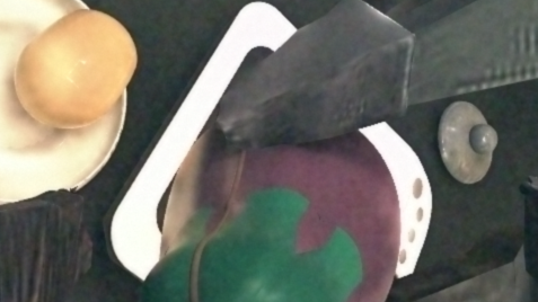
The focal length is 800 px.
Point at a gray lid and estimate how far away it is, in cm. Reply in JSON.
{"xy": [467, 158], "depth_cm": 53.3}
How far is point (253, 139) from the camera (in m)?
0.124
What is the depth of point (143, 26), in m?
0.398
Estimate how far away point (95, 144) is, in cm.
37.0
